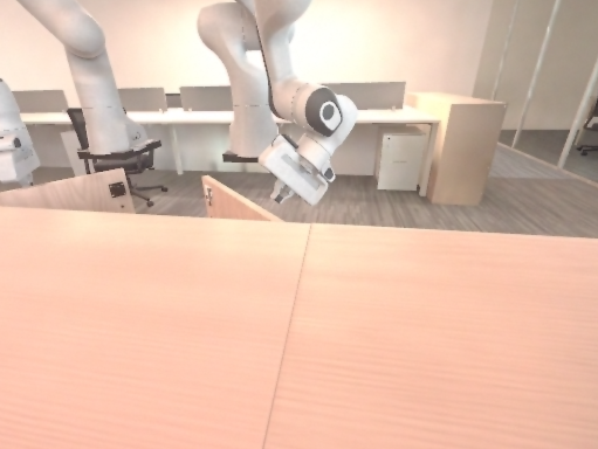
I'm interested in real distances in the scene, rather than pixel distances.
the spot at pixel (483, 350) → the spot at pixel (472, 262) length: 144 mm
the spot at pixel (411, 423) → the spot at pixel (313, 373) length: 76 mm
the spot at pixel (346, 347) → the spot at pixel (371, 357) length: 22 mm
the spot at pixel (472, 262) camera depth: 378 mm
